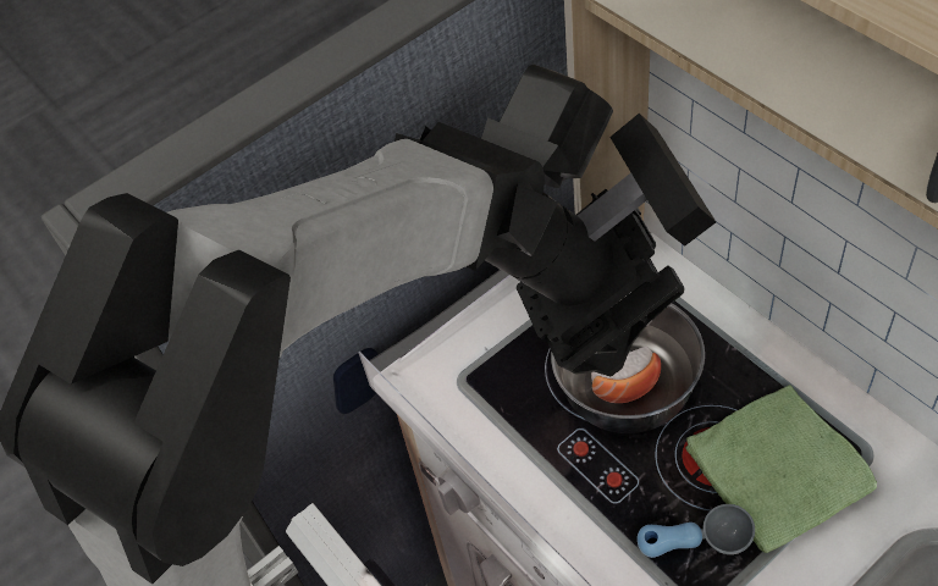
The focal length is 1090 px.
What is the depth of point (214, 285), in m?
0.409
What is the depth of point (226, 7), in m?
2.282
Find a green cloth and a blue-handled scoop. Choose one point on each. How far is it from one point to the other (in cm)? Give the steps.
Green cloth: pixel (766, 440), depth ≈ 83.6 cm
Blue-handled scoop: pixel (734, 526), depth ≈ 80.0 cm
Gap in the image plane ≈ 6.8 cm
Depth gap = 83.6 - 80.0 = 3.6 cm
Distance = sqrt(gap in the image plane^2 + depth gap^2) = sqrt(6.8^2 + 3.6^2) = 7.7 cm
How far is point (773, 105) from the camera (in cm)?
64.8
